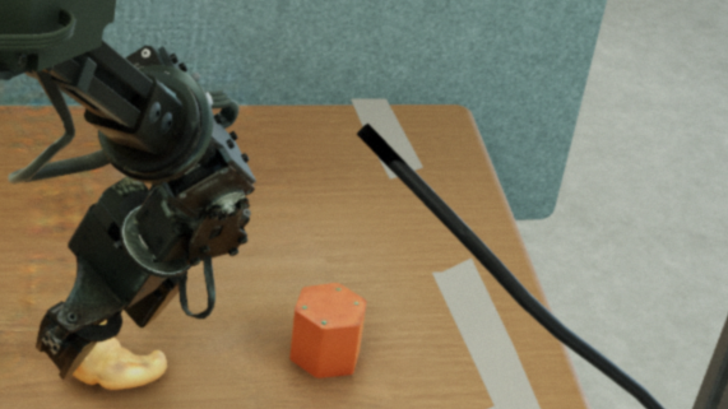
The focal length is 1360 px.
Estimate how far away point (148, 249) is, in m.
0.683
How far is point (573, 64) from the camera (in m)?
1.039
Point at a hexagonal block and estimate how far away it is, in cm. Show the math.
Location: (338, 351)
Edge pixels: (320, 378), (334, 282)
Span in the image = sqrt((334 - 320)**2 + (378 - 282)**2) = 97 px
Actual span ~ 5.7 cm
Depth = focal length * actual span / span in the image = 1360 * 5.7 / 97 = 79.9 cm
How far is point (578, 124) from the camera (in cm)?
231.3
